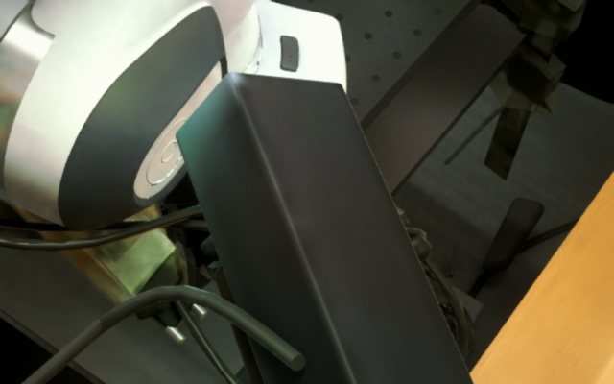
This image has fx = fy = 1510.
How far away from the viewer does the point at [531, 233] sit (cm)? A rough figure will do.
Around 198 cm.
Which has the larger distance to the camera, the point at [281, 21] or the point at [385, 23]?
The point at [385, 23], it's more distant.
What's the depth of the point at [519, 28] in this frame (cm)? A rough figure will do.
Estimated at 109 cm.
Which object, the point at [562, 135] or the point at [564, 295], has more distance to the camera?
The point at [562, 135] is more distant.
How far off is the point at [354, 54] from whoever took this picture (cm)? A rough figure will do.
Around 106 cm.
